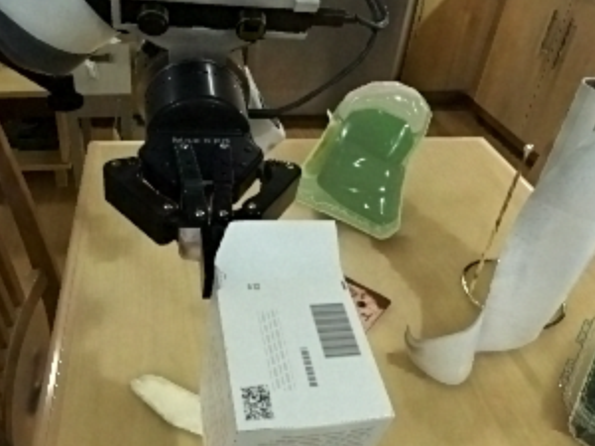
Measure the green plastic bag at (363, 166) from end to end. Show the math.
Actual span ≈ 22.2 cm
Edge pixels: (339, 219), (402, 83)
Span in pixels = sqrt((402 - 339)^2 + (219 - 83)^2) = 150 px
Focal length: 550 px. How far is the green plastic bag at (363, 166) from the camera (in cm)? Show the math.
Distance from the camera = focal length * actual span / span in pixels = 550 * 22.2 / 150 = 81.4 cm
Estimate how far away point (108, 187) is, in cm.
34.3
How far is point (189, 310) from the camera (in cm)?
66.5
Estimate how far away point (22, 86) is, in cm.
191.1
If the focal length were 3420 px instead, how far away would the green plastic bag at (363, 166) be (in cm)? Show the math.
Distance from the camera = focal length * actual span / span in pixels = 3420 * 22.2 / 150 = 506.2 cm
